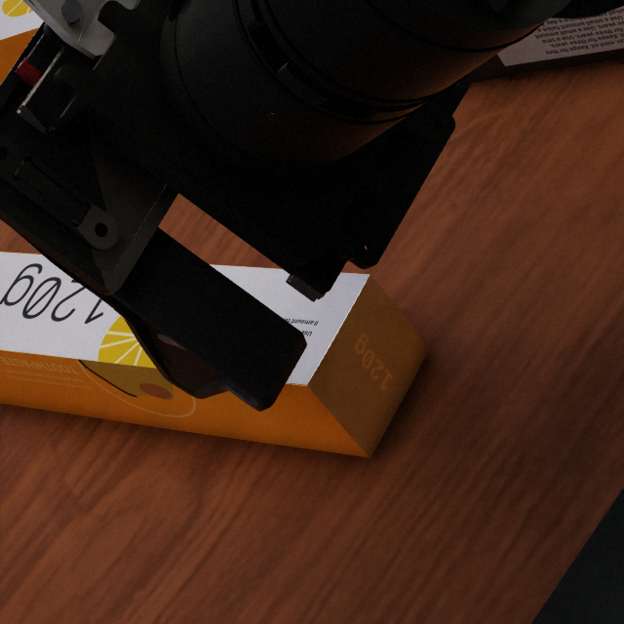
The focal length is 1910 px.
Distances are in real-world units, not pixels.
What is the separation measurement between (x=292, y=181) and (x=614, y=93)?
0.210 metres

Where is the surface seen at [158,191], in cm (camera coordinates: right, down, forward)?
(-3.8, -3.0, 47.7)

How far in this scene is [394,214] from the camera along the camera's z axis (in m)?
0.488

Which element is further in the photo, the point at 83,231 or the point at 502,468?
the point at 502,468

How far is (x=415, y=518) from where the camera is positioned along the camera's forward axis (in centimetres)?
56.9

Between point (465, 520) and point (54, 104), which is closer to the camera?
point (54, 104)

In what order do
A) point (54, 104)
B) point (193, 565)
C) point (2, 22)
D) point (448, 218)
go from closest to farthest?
point (54, 104)
point (193, 565)
point (448, 218)
point (2, 22)

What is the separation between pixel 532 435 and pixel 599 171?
0.348 feet

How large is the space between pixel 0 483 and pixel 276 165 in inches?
10.63

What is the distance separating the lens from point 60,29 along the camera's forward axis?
456 mm

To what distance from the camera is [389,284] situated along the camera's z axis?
0.645 meters

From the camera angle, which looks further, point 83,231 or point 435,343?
point 435,343

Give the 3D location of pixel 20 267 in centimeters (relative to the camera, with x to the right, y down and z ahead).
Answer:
(-10.6, -1.6, 69.8)

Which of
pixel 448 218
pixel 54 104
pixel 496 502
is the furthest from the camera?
pixel 448 218

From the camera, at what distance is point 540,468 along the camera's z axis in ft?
1.821

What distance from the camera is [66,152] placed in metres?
0.469

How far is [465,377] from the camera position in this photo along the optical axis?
0.596m

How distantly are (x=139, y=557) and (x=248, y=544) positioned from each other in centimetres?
4.3

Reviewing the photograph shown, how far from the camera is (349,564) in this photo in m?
0.571

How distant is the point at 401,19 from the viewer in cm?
38.0

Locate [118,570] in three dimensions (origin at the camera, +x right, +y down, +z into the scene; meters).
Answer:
(-0.063, 0.084, 0.624)

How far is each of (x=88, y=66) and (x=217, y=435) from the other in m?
0.205

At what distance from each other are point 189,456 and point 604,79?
19.1 centimetres
